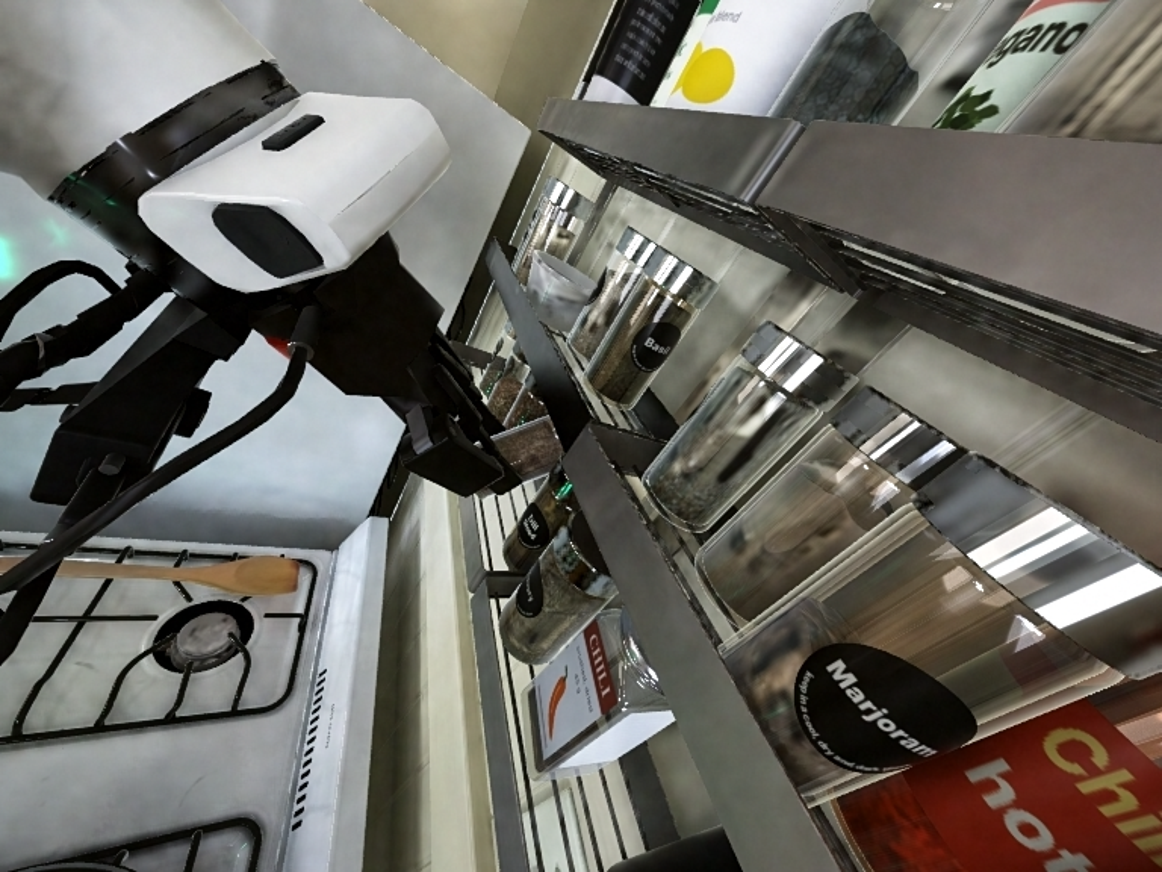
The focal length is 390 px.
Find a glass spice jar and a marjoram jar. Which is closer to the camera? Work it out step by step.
Glass spice jar: pixel (716, 464), depth: about 16.0 cm
Marjoram jar: pixel (937, 682), depth: about 7.4 cm
Comparison: 7.4 < 16.0
Closer: marjoram jar
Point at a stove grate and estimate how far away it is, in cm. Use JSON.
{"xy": [303, 621], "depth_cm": 58.8}
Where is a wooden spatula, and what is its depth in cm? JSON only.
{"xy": [265, 574], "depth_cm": 59.2}
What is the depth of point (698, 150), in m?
0.156
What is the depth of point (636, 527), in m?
0.138
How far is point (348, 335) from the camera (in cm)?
16.9
